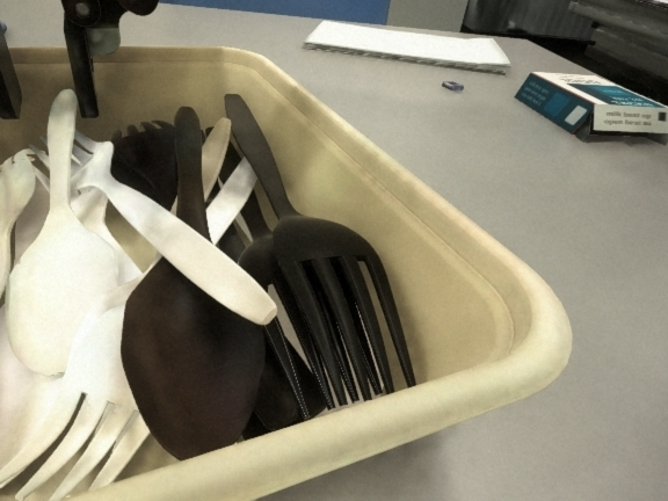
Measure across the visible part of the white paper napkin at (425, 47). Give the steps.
Real size ≈ 21.5 cm
Endpoints: (310, 33), (507, 58)
Size in the image = sqrt((507 - 310)^2 + (58 - 33)^2) = 199 px
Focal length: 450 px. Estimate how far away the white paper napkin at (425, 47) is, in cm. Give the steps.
Distance from the camera = focal length * real size / size in the image = 450 * 21.5 / 199 = 48.6 cm
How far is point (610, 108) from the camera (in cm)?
31.2
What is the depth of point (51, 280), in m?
0.125
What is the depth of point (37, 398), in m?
0.112
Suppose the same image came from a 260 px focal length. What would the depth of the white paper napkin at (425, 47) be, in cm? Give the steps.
Distance from the camera = focal length * real size / size in the image = 260 * 21.5 / 199 = 28.1 cm
